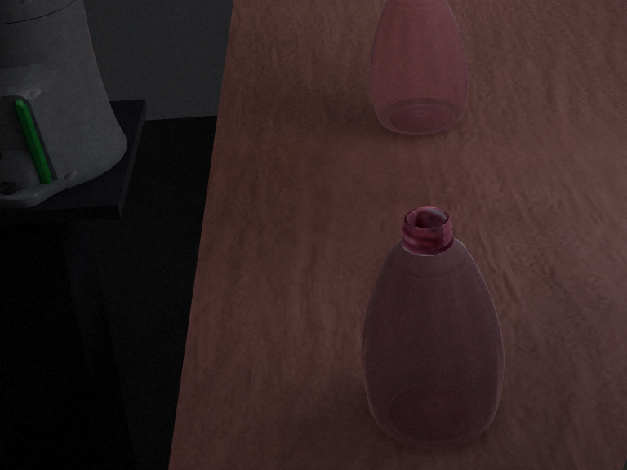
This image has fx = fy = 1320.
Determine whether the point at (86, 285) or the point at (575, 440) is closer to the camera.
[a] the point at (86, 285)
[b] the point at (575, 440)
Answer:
[b]
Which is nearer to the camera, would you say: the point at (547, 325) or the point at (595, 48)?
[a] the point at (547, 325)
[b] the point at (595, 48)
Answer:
[a]
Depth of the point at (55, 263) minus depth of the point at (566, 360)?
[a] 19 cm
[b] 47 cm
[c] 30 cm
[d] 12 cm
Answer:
[c]
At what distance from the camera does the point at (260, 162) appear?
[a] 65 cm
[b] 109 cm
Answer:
[b]
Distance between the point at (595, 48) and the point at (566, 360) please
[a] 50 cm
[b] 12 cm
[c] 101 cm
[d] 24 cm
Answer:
[a]
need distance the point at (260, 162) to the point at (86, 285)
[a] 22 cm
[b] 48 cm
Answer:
[a]
